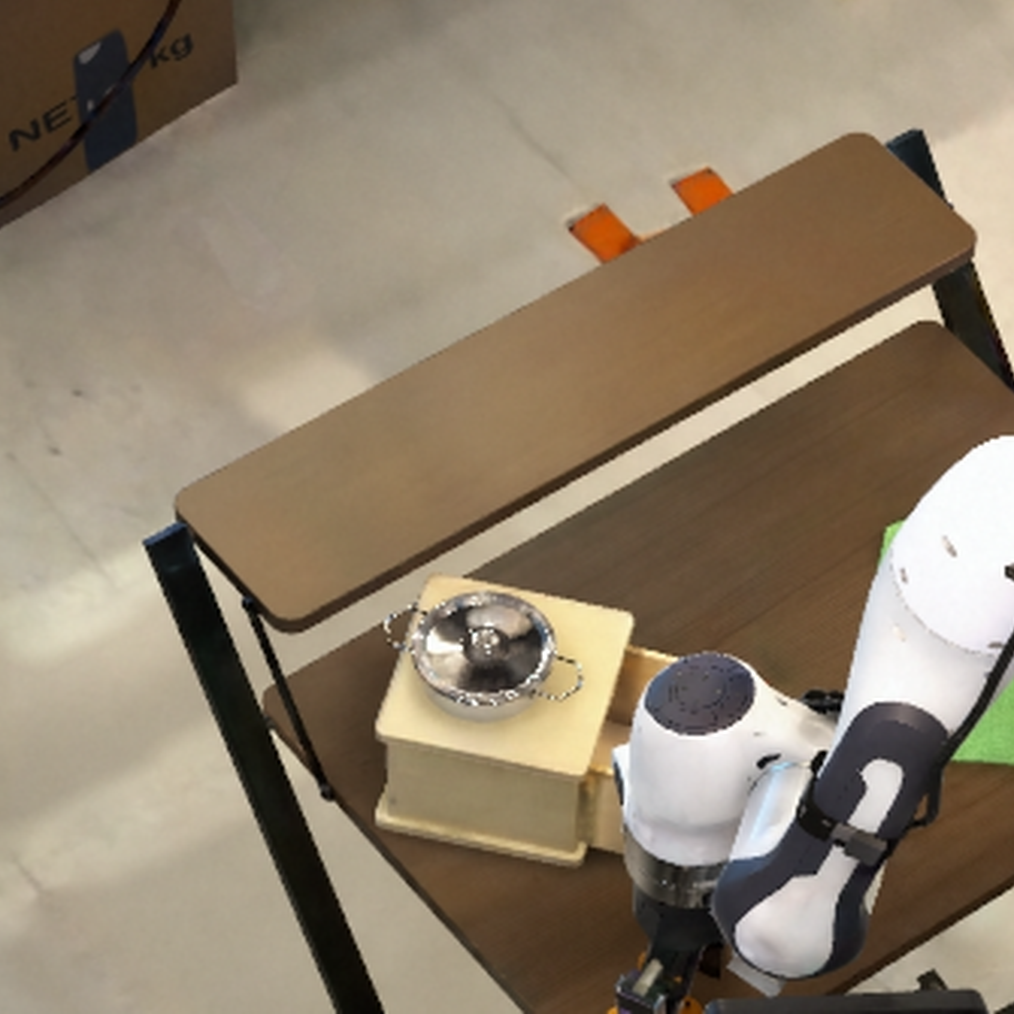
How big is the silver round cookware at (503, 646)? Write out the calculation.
Real size ~ 9.8 cm
Opposite edges: (414, 646), (556, 646)
Apparent size = 556 - 414 = 142 px
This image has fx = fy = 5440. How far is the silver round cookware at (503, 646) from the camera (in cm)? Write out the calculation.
Depth = focal length * real size / apparent size = 5440 * 9.8 / 142 = 375.4 cm
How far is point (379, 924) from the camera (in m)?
4.636
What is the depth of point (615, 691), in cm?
384.8
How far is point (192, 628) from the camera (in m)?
3.828
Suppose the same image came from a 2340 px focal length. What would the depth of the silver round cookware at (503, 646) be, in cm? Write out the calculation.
Depth = focal length * real size / apparent size = 2340 * 9.8 / 142 = 161.5 cm
